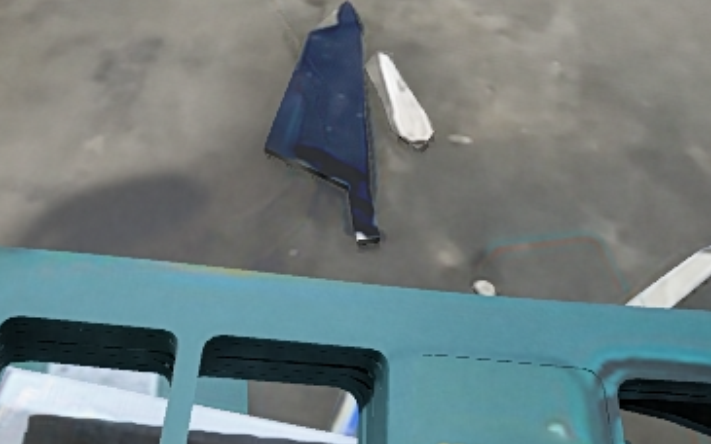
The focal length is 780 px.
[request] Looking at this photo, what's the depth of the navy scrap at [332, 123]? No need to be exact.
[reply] It's roughly 31 centimeters from the lens.
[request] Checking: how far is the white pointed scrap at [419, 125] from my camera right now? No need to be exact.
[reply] Maybe 31 centimeters.
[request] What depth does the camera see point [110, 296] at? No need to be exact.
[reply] 17 centimeters or so.
